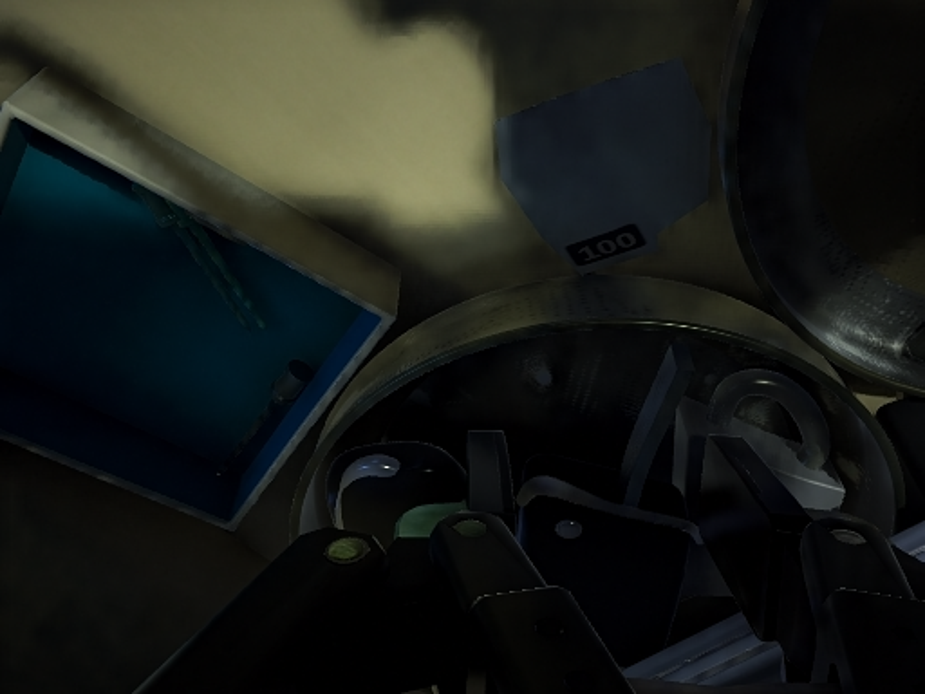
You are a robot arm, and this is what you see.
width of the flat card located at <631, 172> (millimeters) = 35
